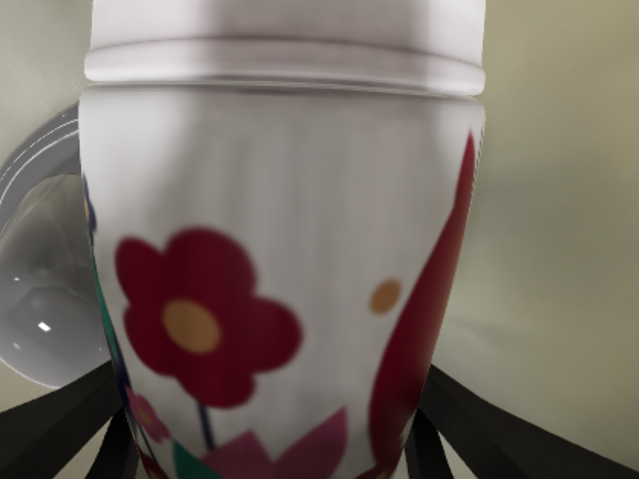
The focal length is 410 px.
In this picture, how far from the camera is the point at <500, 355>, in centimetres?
16
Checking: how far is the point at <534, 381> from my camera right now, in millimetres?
153
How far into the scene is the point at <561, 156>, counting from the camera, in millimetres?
127
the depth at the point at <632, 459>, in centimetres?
12
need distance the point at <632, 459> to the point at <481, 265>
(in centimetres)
12
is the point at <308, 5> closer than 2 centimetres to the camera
no
